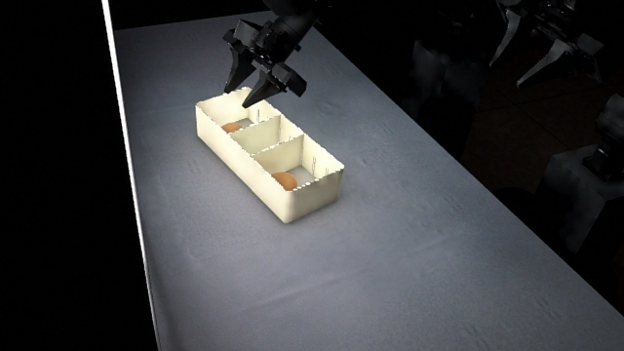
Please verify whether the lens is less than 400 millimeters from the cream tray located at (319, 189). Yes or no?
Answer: no
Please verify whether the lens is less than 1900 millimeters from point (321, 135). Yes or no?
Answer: yes
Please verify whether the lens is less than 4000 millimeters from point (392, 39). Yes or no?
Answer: yes
